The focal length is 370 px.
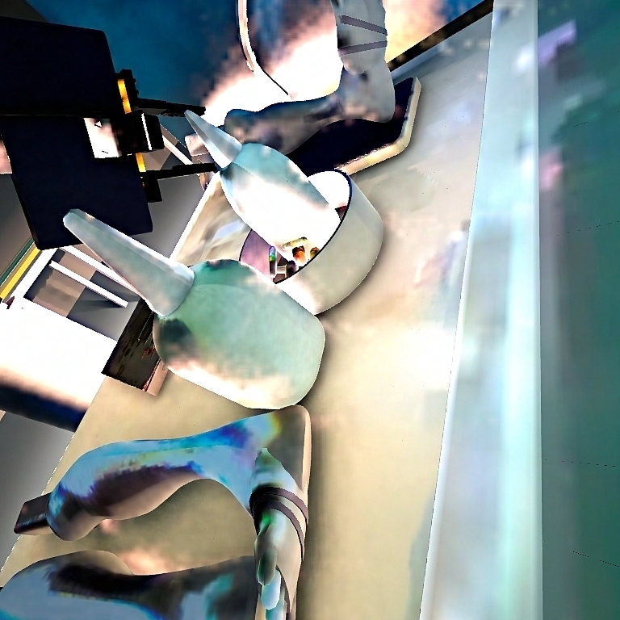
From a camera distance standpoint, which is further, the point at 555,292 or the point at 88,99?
the point at 88,99

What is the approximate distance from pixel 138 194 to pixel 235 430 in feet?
0.77

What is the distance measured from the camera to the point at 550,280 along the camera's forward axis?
0.448ft

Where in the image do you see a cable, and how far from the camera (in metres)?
[253,66], 0.297 metres

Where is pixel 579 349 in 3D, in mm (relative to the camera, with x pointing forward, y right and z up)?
(119, 88, -13)

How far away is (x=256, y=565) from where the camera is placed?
0.12 m

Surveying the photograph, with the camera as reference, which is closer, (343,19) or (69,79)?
(343,19)

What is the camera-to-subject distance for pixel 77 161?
27.3 cm

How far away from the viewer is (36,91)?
251 millimetres

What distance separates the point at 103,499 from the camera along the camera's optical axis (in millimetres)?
188

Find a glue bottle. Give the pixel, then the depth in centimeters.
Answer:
(232, 316), 14.6 centimeters

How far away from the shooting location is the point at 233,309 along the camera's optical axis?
0.15 meters

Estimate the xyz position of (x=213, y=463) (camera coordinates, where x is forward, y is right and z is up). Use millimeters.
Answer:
(157, -41, -66)

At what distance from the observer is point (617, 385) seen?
0.356 ft

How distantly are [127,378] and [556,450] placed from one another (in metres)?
0.29

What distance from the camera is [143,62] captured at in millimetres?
352

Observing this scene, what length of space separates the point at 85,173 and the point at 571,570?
13.59 inches

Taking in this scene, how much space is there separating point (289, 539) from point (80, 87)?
0.32m
